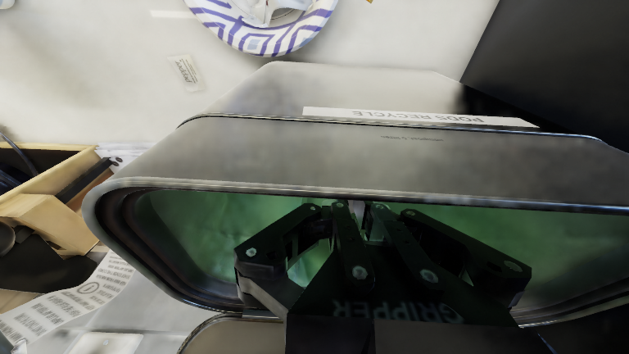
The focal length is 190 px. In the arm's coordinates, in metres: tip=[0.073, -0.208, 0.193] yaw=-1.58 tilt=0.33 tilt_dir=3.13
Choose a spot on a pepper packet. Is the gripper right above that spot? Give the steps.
Pepper packet: pixel (196, 84)
Where the gripper would land: (338, 133)
Gap right in the picture ≈ -0.185 m
Gap up in the picture ≈ 0.052 m
Picture right, in the arm's axes = (cos(yaw), sin(yaw)) = (cos(-1.58), sin(-1.58)) = (-0.009, -1.000)
Picture up, in the arm's axes = (-sin(yaw), cos(yaw)) = (1.000, -0.009)
Move = gap right × picture right + gap up × picture up = -0.185 × (-0.009, -1.000) + 0.052 × (1.000, -0.009) = (0.054, 0.185) m
Goal = tip + move = (0.073, -0.208) + (0.054, 0.185) = (0.127, -0.023) m
Distance to move = √(0.054² + 0.185²) = 0.193 m
Lined up (within 0.02 m)? 0.193 ≥ 0.02, so no
